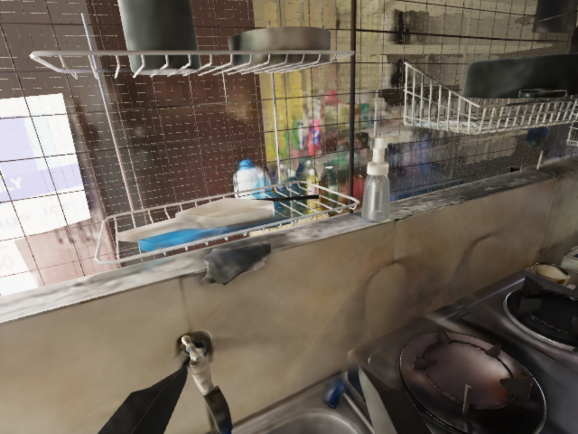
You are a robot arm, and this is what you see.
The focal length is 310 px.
Estimate the left/right move needed to align the gripper with the tap seen at 199,341.
left 14.0cm
Estimate the left/right move needed to align the gripper with the grey rag seen at 230,259.
left 8.3cm
Estimate the left/right move needed to align the gripper with the spot at 188,34.
left 12.0cm
Estimate the left/right move needed to align the gripper with the spot at 218,253.
left 10.6cm
Estimate the left/right move needed to align the gripper with the spot at 163,224.
left 16.7cm
